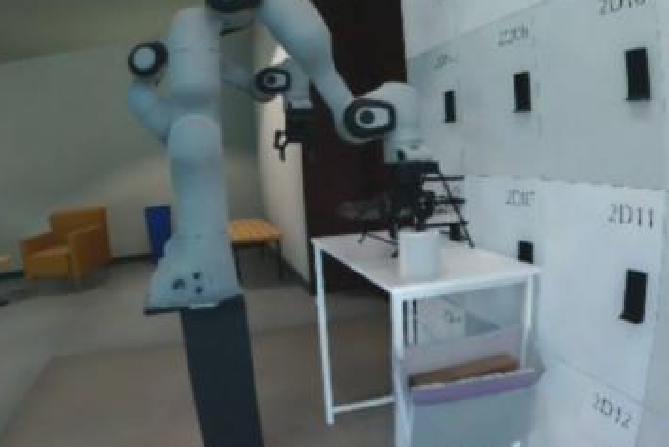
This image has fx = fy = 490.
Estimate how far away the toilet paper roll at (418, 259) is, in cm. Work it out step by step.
Real span ~ 10.8 cm
Edges: (418, 232), (418, 281)
Span in pixels = 281 - 232 = 49 px
Distance from the camera = focal length * real span / span in pixels = 490 * 10.8 / 49 = 108.0 cm
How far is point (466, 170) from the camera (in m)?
1.457
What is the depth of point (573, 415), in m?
1.092
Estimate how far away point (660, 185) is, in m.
0.774
